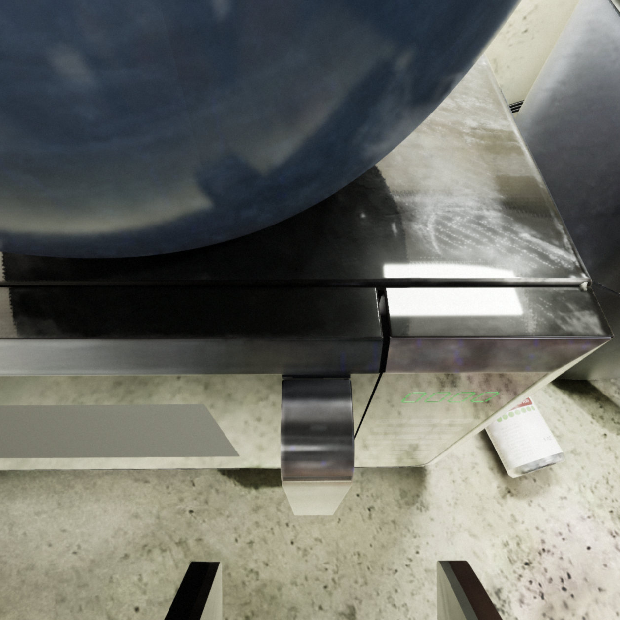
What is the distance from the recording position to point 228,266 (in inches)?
6.58

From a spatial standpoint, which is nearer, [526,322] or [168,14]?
[168,14]

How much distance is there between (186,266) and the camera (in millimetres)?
167

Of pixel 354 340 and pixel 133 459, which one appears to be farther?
pixel 133 459

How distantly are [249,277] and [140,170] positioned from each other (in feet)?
0.322

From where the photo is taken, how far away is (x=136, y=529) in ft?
1.186

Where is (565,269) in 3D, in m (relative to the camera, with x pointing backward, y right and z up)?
(-0.168, 0.109, 0.017)

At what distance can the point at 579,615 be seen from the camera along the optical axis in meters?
0.328

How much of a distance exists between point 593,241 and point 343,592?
35.2 centimetres

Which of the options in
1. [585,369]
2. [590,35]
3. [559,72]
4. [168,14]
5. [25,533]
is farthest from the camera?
[585,369]

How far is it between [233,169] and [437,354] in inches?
4.50

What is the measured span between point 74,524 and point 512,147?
45.9 centimetres

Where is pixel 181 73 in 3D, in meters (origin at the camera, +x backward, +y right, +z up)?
(-0.052, -0.017, 0.031)

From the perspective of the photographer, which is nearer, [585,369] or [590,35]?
[590,35]

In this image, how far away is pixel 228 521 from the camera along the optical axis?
365 millimetres

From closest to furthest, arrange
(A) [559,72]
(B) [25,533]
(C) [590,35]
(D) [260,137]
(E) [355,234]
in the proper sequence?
1. (D) [260,137]
2. (E) [355,234]
3. (C) [590,35]
4. (A) [559,72]
5. (B) [25,533]

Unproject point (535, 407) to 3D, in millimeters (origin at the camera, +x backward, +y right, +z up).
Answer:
(-374, 215, -93)

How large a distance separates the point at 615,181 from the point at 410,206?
194 mm

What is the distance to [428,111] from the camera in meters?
0.104

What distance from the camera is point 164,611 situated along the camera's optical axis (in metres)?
0.330

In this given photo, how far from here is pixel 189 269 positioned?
166 millimetres

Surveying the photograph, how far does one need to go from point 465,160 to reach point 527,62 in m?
0.330

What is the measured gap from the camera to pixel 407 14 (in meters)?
0.060
